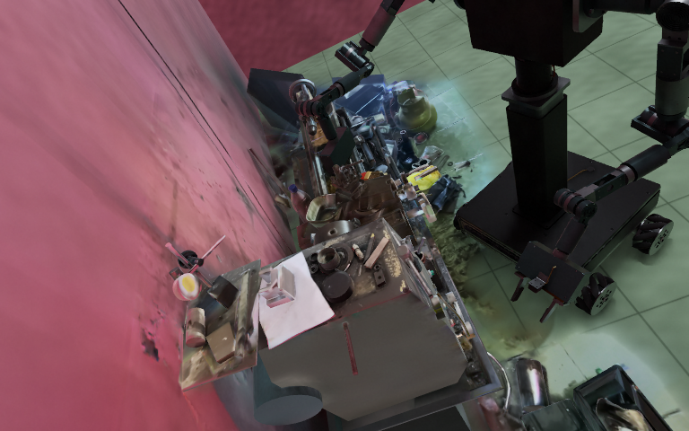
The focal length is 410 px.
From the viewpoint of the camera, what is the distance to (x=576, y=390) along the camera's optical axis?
1.380 m

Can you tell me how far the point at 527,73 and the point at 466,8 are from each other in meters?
0.263

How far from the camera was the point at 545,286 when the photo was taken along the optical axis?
102.3 cm

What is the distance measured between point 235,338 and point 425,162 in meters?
1.801

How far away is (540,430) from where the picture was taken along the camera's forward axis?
1.371m

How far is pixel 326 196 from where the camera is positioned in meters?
1.361

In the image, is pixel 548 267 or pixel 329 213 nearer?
pixel 548 267

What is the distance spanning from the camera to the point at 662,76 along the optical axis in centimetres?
92.5

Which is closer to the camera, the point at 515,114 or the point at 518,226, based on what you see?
the point at 515,114

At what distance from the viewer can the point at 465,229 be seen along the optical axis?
191.9cm

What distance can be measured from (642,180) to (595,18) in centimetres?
92.2

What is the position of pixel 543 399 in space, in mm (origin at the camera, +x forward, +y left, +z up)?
(1451, -698, -644)

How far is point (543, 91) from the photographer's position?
1.258 m

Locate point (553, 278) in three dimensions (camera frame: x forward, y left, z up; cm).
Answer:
(100.9, -51.2, -15.4)

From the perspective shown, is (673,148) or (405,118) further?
(405,118)

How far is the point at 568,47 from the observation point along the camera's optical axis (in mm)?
1056

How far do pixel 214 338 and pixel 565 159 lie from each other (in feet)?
4.357

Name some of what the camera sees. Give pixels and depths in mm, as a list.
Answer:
- pinkish-white angular block [284, 283]: 835 mm
- white paper sheet [287, 318]: 835 mm
- green gas bottle [414, 114]: 2708 mm
- white yellow disc [186, 289]: 801 mm
- brown block [221, 349]: 861 mm
